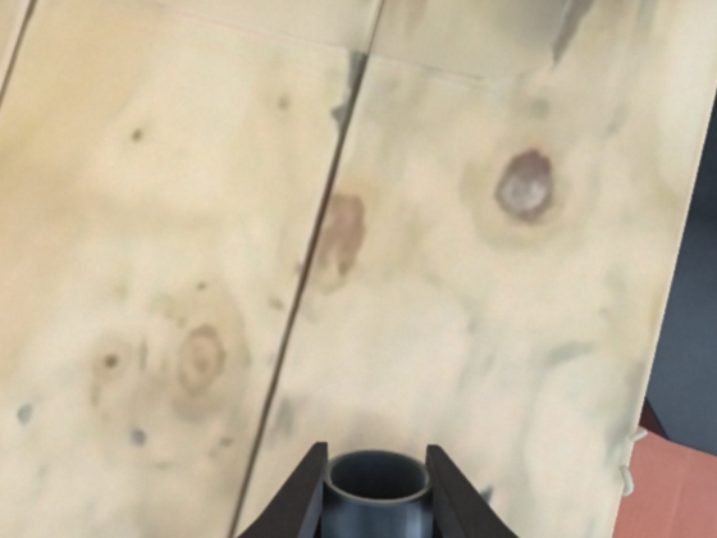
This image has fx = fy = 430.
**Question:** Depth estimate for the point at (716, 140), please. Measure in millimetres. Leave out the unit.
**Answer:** 465

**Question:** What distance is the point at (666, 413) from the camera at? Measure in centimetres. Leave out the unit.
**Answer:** 45.7

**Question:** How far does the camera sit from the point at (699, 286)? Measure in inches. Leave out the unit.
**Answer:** 18.1

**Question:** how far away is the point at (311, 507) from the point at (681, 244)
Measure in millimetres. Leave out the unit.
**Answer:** 529

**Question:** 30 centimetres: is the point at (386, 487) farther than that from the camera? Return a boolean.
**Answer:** False

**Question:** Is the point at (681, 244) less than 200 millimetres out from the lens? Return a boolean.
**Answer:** False

